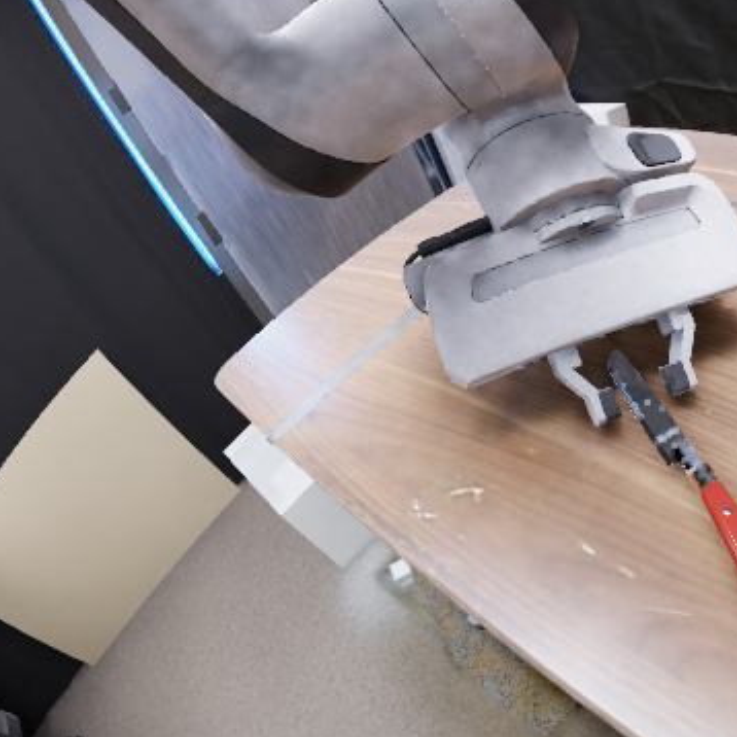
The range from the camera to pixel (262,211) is 68.8 in.
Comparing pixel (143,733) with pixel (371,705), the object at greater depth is pixel (143,733).
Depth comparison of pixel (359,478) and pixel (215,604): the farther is pixel (215,604).
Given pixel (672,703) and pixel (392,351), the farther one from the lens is pixel (392,351).
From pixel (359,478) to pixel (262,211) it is 64.3 in.
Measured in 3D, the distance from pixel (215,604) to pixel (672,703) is 65.6 in.
